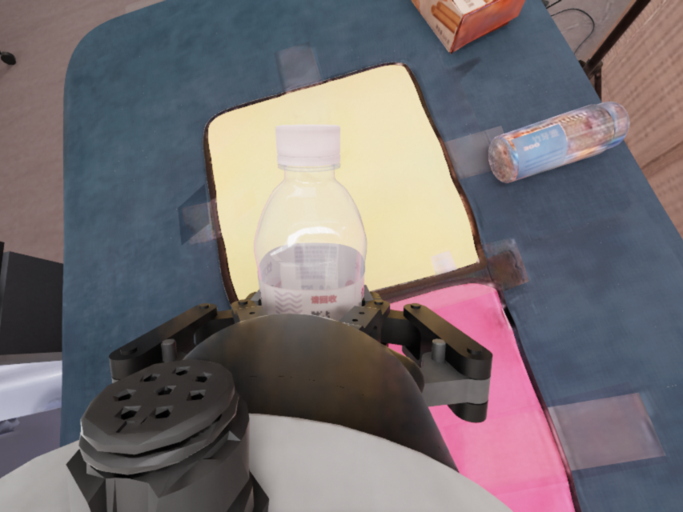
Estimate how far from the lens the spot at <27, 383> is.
Approximately 72.4 centimeters
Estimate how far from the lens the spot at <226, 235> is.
Approximately 37.6 centimeters
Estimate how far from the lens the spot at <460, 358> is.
Approximately 11.0 centimeters
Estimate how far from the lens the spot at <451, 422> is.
Approximately 30.2 centimeters
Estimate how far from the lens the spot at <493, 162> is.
Approximately 35.3 centimeters
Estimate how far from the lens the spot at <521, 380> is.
Approximately 30.5 centimeters
